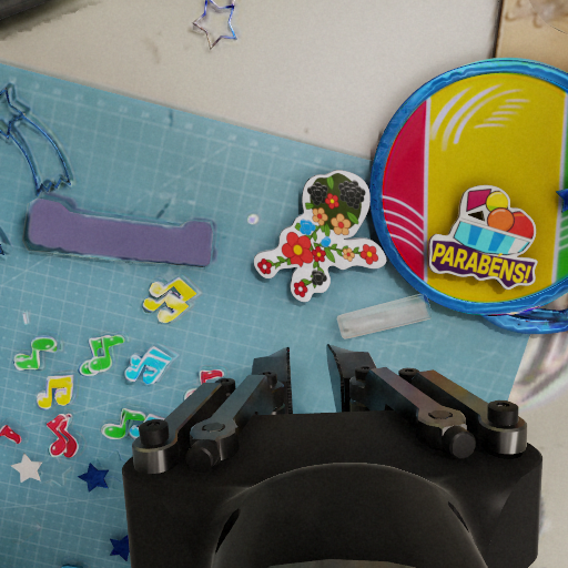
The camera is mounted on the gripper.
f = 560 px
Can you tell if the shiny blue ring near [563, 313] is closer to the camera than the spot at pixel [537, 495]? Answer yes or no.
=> No
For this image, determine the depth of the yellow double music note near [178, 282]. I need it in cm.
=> Roughly 26.2 cm.
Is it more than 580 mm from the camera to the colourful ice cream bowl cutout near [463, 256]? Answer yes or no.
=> No
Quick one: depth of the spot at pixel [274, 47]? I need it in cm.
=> The depth is 24.8 cm.
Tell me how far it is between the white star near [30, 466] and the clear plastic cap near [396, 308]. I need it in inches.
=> Straight line: 7.7 in.
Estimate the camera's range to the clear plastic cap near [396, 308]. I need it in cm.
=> I'd estimate 25.6 cm.
